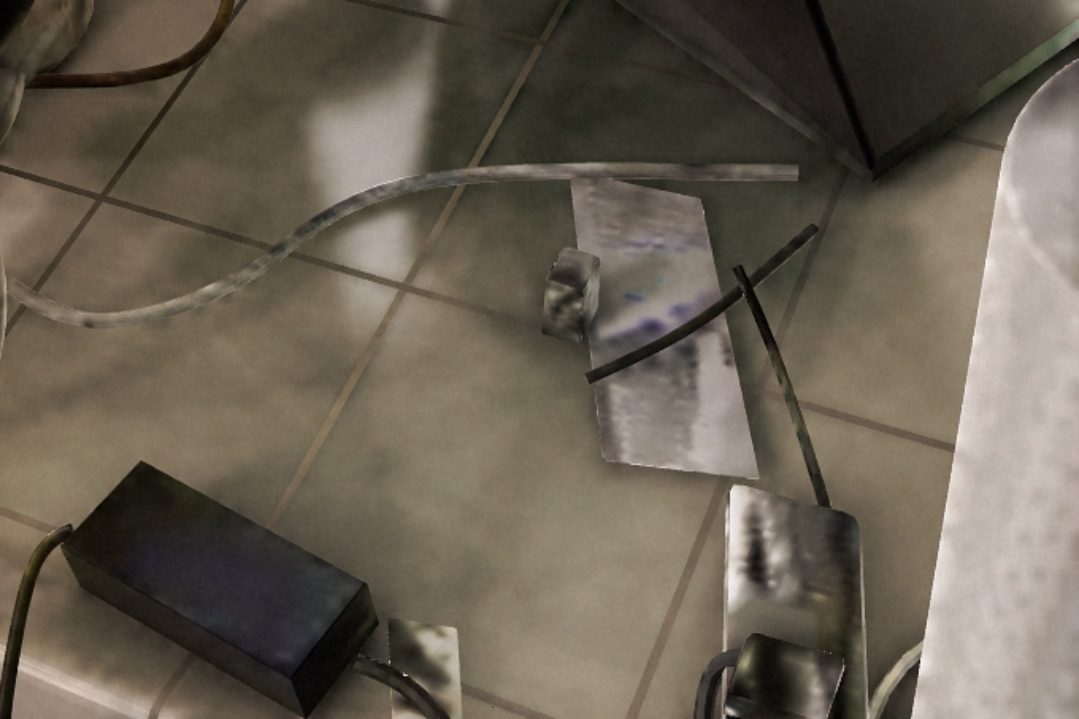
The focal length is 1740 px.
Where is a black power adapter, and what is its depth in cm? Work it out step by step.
Pixel: (142, 526)
Opposite edges: (94, 509), (350, 660)
Size in the image = √((350 − 94)² + (660 − 509)²) = 297 px
Real size ≈ 10.9 cm
Depth = focal length × real size / size in the image = 1740 × 10.9 / 297 = 63.9 cm
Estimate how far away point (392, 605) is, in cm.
62.6
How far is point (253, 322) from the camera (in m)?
0.718
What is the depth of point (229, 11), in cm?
83.7
